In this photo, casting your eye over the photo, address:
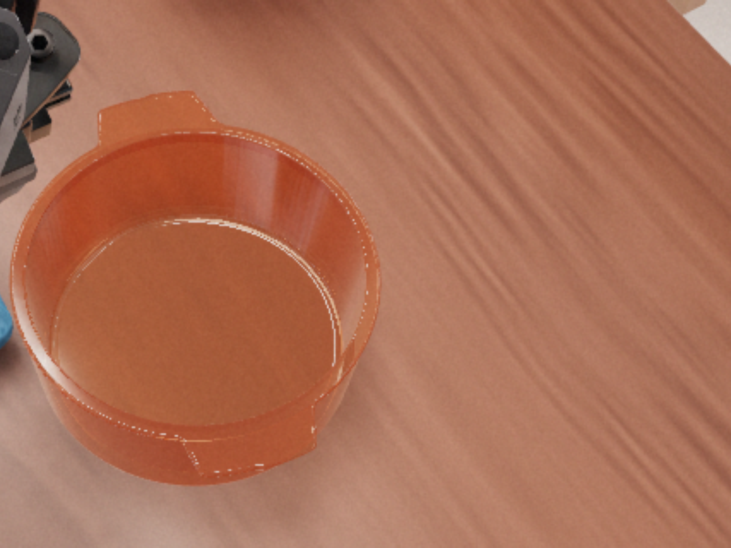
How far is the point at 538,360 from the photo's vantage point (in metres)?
0.35

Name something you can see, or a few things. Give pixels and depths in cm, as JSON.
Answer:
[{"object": "orange pot", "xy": [170, 309], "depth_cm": 34.1}]

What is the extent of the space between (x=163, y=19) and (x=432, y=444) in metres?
0.16

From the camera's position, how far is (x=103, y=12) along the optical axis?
1.287 feet

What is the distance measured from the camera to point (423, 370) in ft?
1.13

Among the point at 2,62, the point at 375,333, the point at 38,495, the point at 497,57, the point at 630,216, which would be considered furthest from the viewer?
the point at 497,57

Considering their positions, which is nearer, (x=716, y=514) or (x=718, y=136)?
(x=716, y=514)

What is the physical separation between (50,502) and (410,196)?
132 mm

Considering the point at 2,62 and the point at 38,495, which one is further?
the point at 38,495

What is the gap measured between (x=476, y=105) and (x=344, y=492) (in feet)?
0.43

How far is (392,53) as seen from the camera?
1.305 ft

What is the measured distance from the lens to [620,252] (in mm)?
370

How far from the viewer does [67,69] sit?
0.706 feet

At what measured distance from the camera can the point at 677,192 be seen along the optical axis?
38.4 centimetres

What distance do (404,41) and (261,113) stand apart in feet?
0.18

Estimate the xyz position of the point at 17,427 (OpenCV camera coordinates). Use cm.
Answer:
(-8.6, 3.8, 32.2)

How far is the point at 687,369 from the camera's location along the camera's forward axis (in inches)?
13.91

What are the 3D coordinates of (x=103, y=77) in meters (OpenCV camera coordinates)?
(-0.077, -0.057, 0.380)
